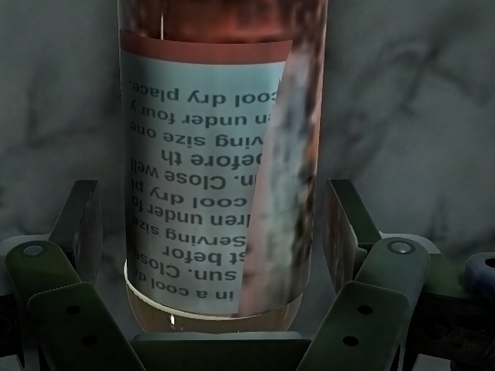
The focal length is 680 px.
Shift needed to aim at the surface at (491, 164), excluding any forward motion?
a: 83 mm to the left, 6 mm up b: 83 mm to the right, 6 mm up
b
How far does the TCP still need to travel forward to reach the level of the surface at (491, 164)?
15 mm
